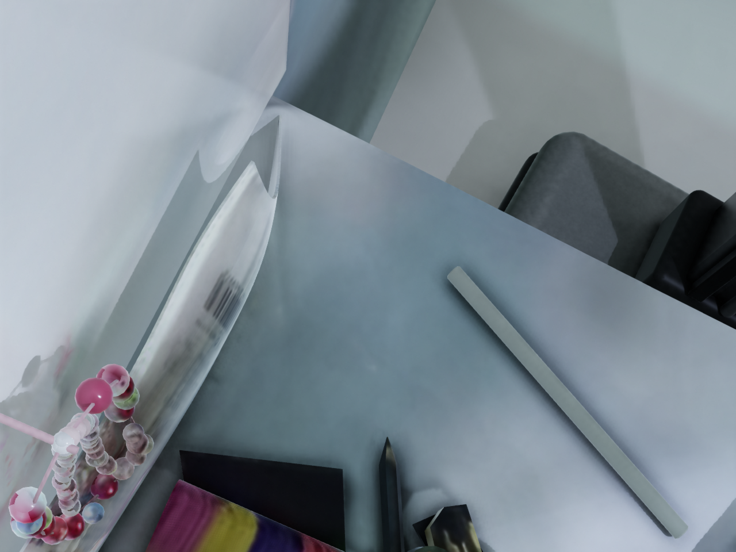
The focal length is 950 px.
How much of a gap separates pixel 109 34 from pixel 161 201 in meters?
0.111

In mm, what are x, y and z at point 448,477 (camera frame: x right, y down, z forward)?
(32, 79, 374)

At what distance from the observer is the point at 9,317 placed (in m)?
0.221

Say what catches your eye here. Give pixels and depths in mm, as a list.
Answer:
- glue stick (459,282): 399 mm
- black pencil (393,545): 353 mm

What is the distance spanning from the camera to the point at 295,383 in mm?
378

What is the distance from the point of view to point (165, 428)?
0.334 m

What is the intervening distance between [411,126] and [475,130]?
90 mm

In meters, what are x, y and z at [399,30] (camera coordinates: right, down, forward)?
(0.033, -0.254, 0.991)

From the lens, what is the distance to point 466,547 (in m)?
0.352

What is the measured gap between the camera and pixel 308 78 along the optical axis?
1.707ft

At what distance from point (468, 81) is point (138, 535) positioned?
1.098m

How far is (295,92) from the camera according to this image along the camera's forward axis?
0.497 m

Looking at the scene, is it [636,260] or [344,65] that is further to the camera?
[636,260]

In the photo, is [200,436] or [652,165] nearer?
[200,436]

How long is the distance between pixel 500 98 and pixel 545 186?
308 millimetres

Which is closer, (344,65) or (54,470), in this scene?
(54,470)

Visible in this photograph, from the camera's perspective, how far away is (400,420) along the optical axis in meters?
0.379

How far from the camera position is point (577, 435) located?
38.9cm
